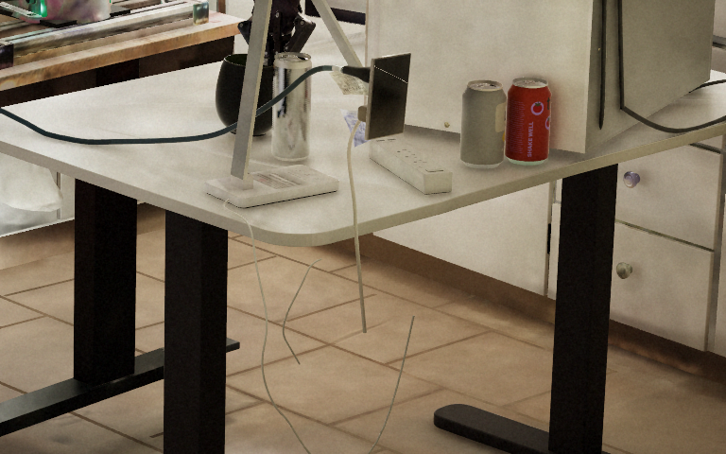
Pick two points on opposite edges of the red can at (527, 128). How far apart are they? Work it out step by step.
True size: about 13.3 cm
Edge pixels: (526, 165), (530, 77)
Size in the image = sqrt((530 - 526)^2 + (165 - 77)^2) = 88 px
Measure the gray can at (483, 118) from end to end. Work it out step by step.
True size: about 13.2 cm
Edge pixels: (481, 168), (485, 80)
Size in the image = sqrt((485 - 481)^2 + (168 - 80)^2) = 88 px
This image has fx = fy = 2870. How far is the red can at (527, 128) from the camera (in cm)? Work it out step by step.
Depth = focal length * true size / size in the image = 2870 * 13.3 / 88 = 433.8 cm
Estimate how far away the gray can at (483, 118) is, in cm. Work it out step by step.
Depth = focal length * true size / size in the image = 2870 * 13.2 / 88 = 430.5 cm
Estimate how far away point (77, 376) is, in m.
5.065
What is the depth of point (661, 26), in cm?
449.4
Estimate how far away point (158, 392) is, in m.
5.430
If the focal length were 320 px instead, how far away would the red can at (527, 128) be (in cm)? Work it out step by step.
Depth = focal length * true size / size in the image = 320 * 13.3 / 88 = 48.4 cm
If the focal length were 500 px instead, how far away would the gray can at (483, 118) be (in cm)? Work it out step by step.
Depth = focal length * true size / size in the image = 500 * 13.2 / 88 = 75.0 cm
